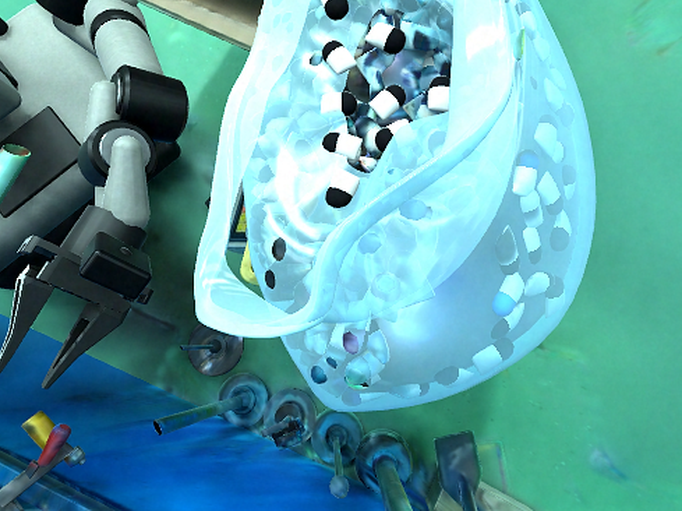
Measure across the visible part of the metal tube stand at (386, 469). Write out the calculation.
Real size ≈ 10.8 cm
Endpoints: (355, 469), (412, 469)
Size in the image = 412 - 355 = 57 px
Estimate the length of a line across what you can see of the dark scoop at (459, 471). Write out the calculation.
Real size ≈ 7.9 cm
Endpoints: (438, 475), (482, 468)
Size in the image = sqrt((482 - 438)^2 + (475 - 468)^2) = 45 px
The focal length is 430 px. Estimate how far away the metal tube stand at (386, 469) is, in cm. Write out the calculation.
Depth = focal length * real size / size in the image = 430 * 10.8 / 57 = 81.5 cm
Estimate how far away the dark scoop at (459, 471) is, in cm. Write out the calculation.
Depth = focal length * real size / size in the image = 430 * 7.9 / 45 = 75.5 cm
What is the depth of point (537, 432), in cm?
84.8
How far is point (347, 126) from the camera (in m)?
0.380
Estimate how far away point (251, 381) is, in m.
0.905
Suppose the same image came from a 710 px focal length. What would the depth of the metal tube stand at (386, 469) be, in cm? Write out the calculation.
Depth = focal length * real size / size in the image = 710 * 10.8 / 57 = 134.5 cm
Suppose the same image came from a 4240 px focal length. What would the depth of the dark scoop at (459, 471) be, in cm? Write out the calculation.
Depth = focal length * real size / size in the image = 4240 * 7.9 / 45 = 744.4 cm
